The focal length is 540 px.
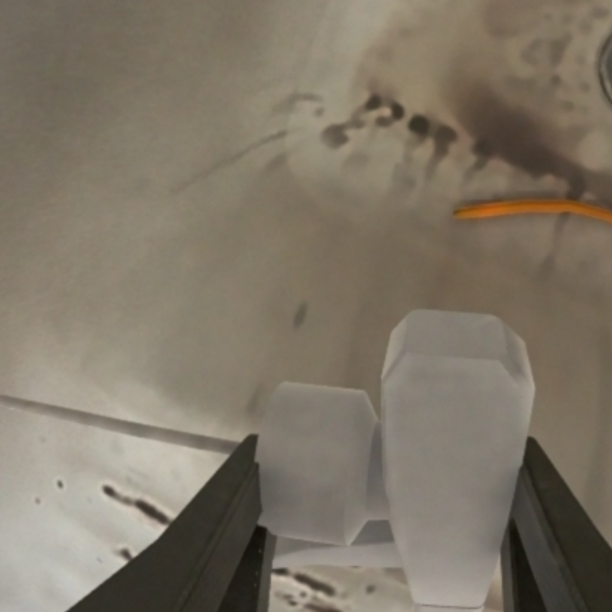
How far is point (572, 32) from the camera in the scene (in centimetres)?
24.8

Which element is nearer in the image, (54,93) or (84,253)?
(54,93)

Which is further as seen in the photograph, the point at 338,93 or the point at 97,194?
the point at 338,93

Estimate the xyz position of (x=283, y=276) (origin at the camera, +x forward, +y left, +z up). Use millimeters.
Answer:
(280, 12, 15)

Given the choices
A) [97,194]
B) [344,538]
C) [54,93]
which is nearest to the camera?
[344,538]

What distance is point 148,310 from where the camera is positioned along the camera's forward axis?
0.240m

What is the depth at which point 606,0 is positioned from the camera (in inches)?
9.06

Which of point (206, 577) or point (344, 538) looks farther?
point (344, 538)

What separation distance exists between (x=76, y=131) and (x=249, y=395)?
125 millimetres

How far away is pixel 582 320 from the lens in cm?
29.7

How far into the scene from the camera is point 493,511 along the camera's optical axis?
8.7cm

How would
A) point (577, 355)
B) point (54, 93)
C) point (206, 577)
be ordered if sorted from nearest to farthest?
point (206, 577), point (54, 93), point (577, 355)

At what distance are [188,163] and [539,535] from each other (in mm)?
219

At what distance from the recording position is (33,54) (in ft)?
0.445

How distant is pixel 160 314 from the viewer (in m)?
0.242

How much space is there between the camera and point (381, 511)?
0.304 ft

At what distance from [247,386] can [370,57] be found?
195mm

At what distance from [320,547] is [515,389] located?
6.0 centimetres

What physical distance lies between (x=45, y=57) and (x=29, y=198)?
0.049 m

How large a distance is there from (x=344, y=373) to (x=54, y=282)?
0.132 m

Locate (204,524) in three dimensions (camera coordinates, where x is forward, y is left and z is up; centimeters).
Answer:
(7.4, 1.6, -3.2)

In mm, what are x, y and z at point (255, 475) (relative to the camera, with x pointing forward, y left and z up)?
(87, 9, -28)

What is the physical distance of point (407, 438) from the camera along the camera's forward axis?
8.3 centimetres
